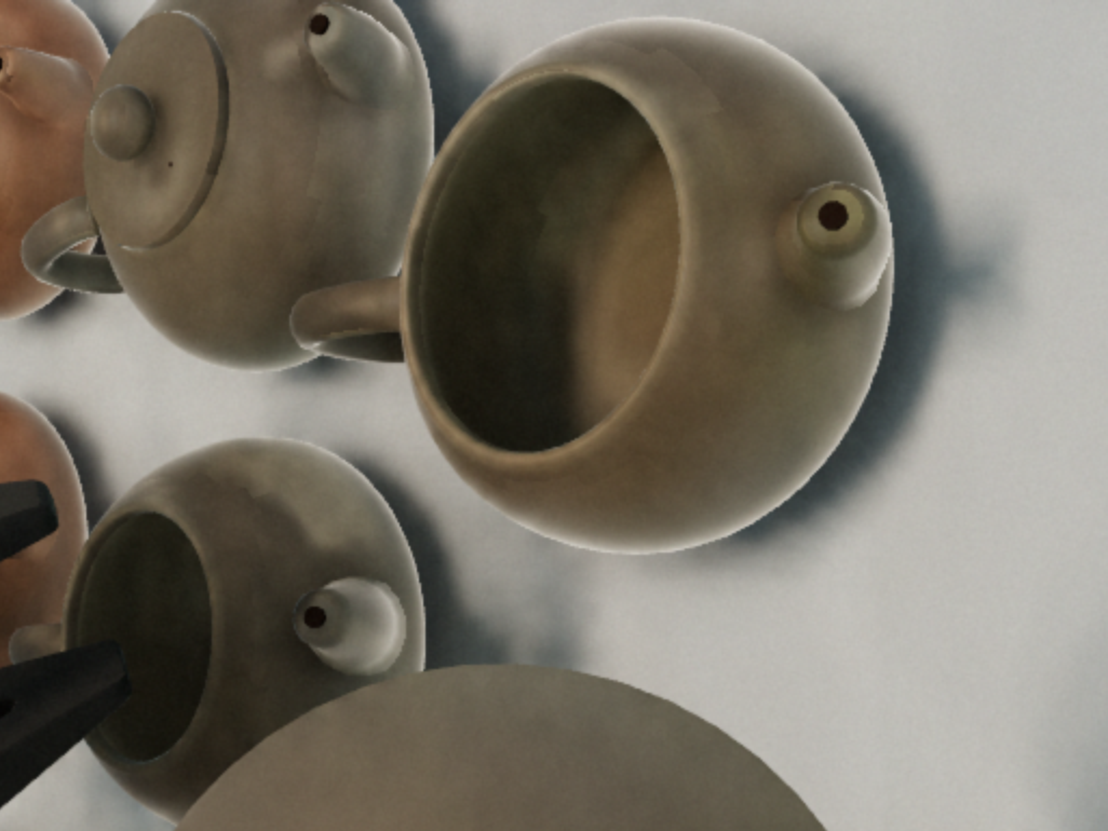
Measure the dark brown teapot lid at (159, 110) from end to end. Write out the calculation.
Actual size ≈ 4.4 cm
Opposite edges: (136, 250), (176, 11)
Size in pixels = sqrt((176 - 136)^2 + (250 - 11)^2) = 242 px
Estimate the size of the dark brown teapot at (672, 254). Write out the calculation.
Actual size ≈ 7.6 cm
Opposite edges: (468, 486), (822, 85)
Size in pixels = sqrt((822 - 468)^2 + (486 - 85)^2) = 535 px
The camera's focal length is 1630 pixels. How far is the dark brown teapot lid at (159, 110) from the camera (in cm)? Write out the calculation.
Distance = focal length * actual size / size in pixels = 1630 * 4.4 / 242 = 29.6 cm
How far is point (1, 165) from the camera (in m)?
0.36
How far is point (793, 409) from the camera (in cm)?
22.1
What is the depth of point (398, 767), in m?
0.12
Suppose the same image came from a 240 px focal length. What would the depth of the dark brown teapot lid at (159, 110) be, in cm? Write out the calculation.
Distance = focal length * actual size / size in pixels = 240 * 4.4 / 242 = 4.4 cm
